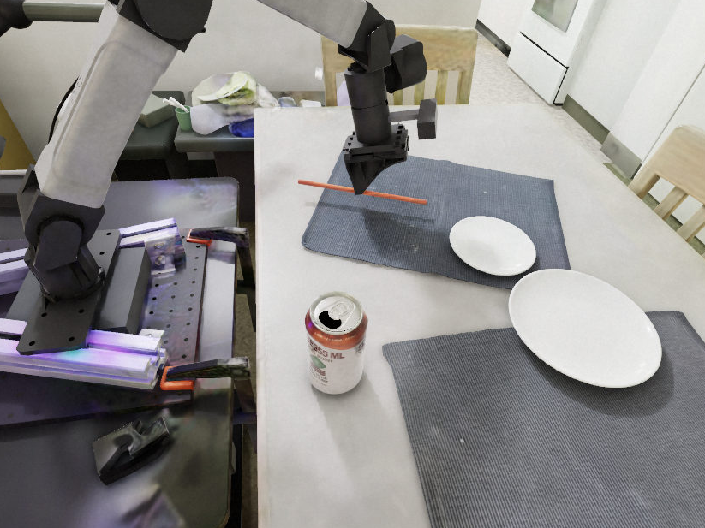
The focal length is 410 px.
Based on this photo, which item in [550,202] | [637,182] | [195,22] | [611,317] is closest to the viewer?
[195,22]

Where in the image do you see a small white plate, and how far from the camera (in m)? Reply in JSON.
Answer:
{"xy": [468, 240], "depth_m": 0.682}

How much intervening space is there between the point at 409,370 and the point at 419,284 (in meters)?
0.15

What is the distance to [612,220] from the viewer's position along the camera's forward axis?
0.76 meters

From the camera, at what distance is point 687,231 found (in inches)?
30.94

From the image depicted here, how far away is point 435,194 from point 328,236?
0.24m

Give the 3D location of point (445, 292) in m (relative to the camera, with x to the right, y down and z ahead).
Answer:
(0.138, 0.041, 0.610)

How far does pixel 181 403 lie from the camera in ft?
1.60

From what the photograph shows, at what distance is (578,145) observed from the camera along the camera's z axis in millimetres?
948

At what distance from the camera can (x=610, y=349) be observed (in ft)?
1.78

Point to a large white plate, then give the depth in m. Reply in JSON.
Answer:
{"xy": [616, 356], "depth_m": 0.535}

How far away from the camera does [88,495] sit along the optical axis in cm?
42.5

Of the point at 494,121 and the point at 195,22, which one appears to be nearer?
the point at 195,22

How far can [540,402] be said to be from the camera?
1.619 feet

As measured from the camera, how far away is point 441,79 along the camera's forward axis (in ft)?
3.66

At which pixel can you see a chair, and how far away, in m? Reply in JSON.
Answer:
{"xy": [695, 168], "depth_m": 0.763}

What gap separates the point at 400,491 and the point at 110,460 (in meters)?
0.30

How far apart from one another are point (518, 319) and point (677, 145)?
21.83 inches

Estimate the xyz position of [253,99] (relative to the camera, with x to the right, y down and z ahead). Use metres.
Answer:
(-0.343, -0.571, 1.427)

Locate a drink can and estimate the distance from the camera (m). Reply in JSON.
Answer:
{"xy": [340, 314], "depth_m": 0.423}

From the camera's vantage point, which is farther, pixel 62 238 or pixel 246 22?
pixel 246 22
